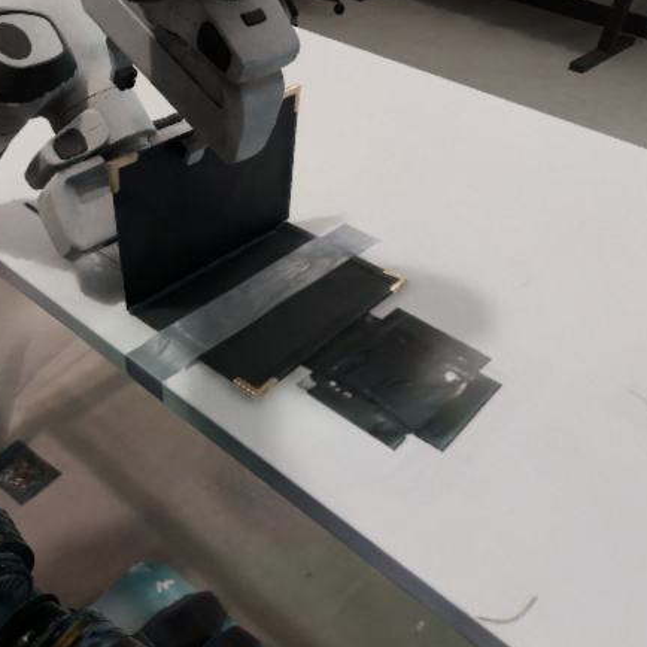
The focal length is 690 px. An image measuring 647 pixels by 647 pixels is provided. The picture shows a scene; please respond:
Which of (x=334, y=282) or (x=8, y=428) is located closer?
(x=334, y=282)

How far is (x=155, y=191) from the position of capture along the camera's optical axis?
594 mm

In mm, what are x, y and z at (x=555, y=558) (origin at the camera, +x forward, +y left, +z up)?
(498, -163, -166)

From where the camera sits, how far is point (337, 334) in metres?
0.647

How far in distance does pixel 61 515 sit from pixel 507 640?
1.062m

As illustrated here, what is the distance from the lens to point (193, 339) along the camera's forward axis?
0.620 m

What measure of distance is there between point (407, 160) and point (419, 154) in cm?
2.6

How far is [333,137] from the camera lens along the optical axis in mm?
959

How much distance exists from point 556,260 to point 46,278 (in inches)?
21.44

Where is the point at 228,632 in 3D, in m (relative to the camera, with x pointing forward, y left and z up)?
(1.096, 0.153, -0.502)

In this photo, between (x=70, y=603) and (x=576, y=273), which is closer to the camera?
(x=576, y=273)

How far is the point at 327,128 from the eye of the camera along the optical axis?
38.52 inches

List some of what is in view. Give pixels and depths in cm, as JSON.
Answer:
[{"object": "black rectangular cover", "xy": [354, 294], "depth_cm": 69.4}]

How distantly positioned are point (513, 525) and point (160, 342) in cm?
33.0

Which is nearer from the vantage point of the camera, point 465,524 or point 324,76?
point 465,524

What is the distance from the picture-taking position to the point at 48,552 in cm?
122.9

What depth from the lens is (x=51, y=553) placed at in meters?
1.228

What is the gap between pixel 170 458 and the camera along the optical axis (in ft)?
4.664
